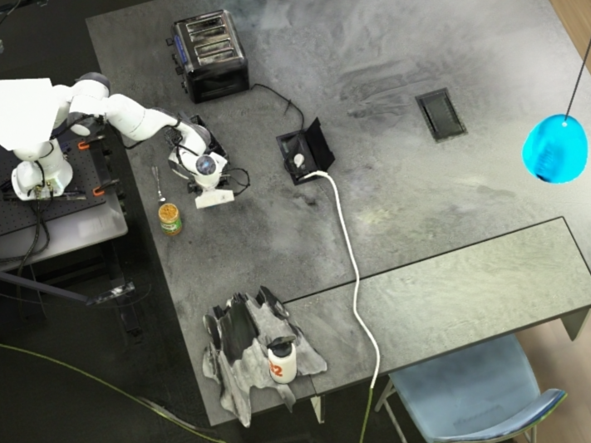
Q: The grey cloth at pixel (239, 359) is how far from the white cable at pixel (376, 368)? Reply in plain English.
A: Between the white cable at pixel (376, 368) and the grey cloth at pixel (239, 359), the distance is 0.47 m.
Q: need distance the point at (254, 169) to the light blue seat at pixel (477, 406)
Reply in plain English.
A: distance from the point at (254, 169) to the light blue seat at pixel (477, 406) is roughly 1.20 m
Q: What depth does the camera see the grey cloth at pixel (239, 359) at? Reply in plain English.
A: Judging by eye, the grey cloth at pixel (239, 359) is 4.23 m from the camera.
